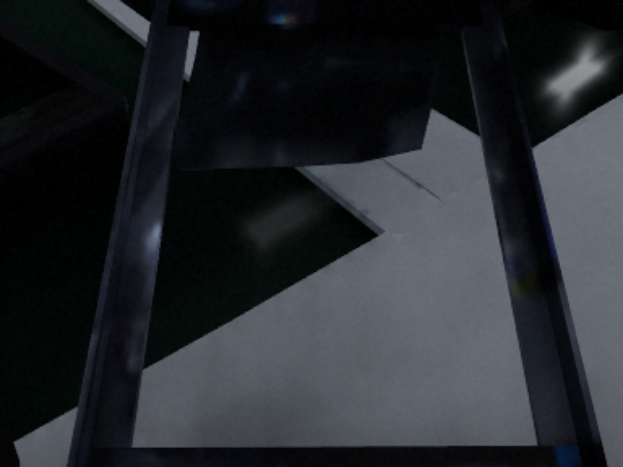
The scene depth at the surface at 154,166 is 12.1cm.
From where the picture was taken, the surface at 190,441 is about 15.3cm away.
The scene depth at the surface at 356,119 is 13.0cm.
Of the surface at 245,289 and the surface at 249,55, the lower depth value goes to the surface at 249,55.
The distance between the lens and the surface at 91,205 is 22.5cm.
The z-distance from the camera to the surface at 584,179 is 22.2cm.
